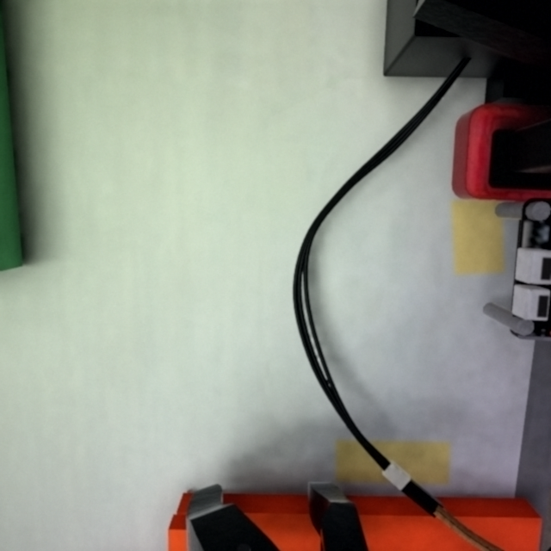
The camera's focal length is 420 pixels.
What lateral and vertical jog brings the TCP onto the line toward the surface at (308,380) in m? No need to be exact. Digits only. Use signs: + is left and up. Answer: (-0.01, +0.04)
Compared with the jaws, is the surface at (103,491) on the left or the right? Answer: left
by how far is the surface at (8,339) above or below the gripper axis in the wrist cam image
Use m. No need to be exact. Digits only. Positive means up. Answer: +0.05
Horizontally speaking, is the surface at (8,339) right of the tool tip? True or false? Answer: false
find the forward offset of the surface at (103,491) from the fingertips along the gripper's axis
Use m. No need to be exact. Digits only. Answer: 0.01
